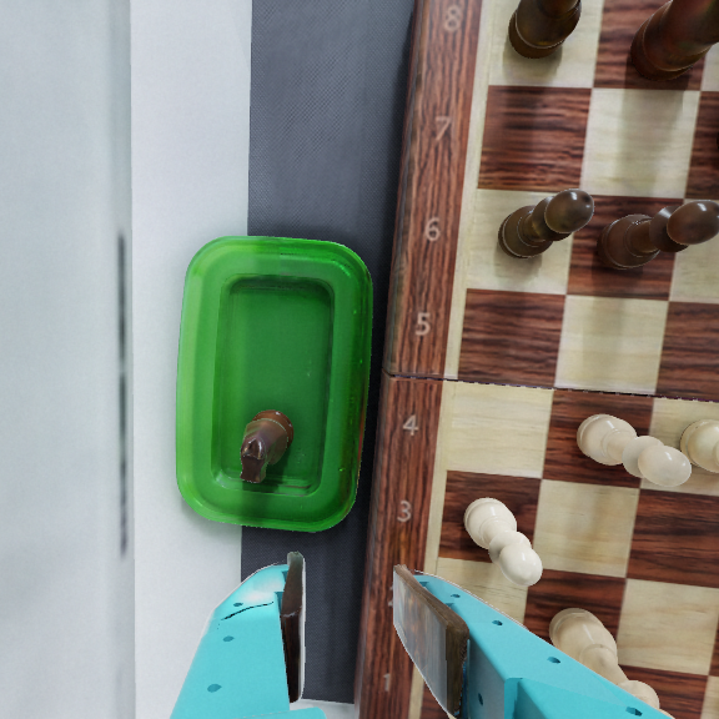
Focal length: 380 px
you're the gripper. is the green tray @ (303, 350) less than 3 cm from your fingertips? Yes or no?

no

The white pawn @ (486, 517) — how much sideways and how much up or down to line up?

right: 5.1 cm; up: 0.4 cm

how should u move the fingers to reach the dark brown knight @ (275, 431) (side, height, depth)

left: 1.6 cm; up: 2.9 cm; forward: 3.9 cm

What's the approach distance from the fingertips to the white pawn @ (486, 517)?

2.6 cm

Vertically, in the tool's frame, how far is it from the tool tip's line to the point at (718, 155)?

up: 11.3 cm

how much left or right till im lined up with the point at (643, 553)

right: 10.4 cm

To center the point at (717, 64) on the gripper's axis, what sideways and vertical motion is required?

right: 11.4 cm; up: 13.9 cm

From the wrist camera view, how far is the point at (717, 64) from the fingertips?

18.0 cm

